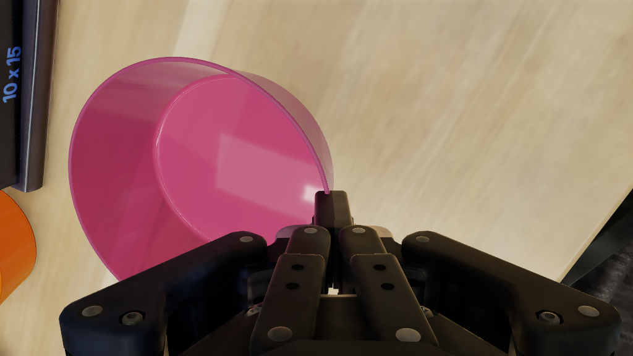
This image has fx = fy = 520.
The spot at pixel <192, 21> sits 34 cm from the camera.
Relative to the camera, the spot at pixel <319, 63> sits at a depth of 32 cm.
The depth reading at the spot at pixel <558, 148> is 30 cm.
